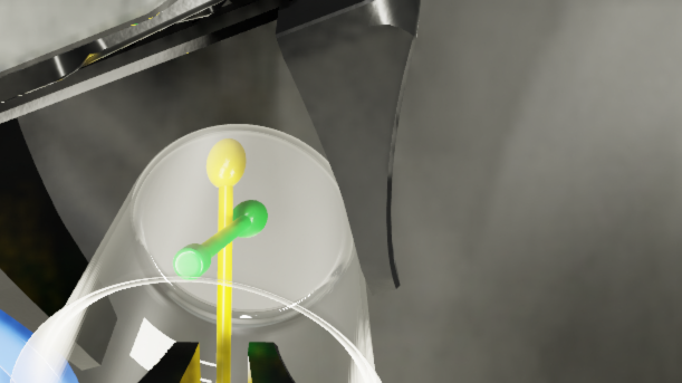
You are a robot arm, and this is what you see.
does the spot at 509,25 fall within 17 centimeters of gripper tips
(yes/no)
yes
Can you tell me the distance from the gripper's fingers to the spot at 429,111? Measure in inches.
3.8 inches
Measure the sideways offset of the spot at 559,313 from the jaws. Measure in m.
right 0.109 meters
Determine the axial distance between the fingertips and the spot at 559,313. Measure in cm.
5.6 centimeters
